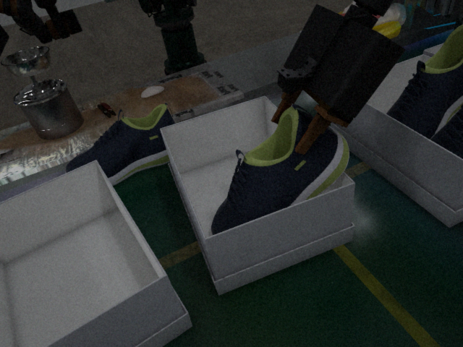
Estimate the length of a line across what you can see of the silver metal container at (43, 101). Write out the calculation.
Physical size ≈ 22.4 cm
Edge pixels: (19, 51), (61, 137)
Apparent size = √((61 - 19)² + (137 - 51)²) = 96 px
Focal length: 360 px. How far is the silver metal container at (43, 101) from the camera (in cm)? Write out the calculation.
Distance from the camera = focal length · physical size / apparent size = 360 · 22.4 / 96 = 84.0 cm
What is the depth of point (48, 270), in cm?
60.8
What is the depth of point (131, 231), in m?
0.65
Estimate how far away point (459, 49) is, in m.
0.64
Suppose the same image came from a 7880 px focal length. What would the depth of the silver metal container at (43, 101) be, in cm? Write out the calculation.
Distance from the camera = focal length · physical size / apparent size = 7880 · 22.4 / 96 = 1838.7 cm
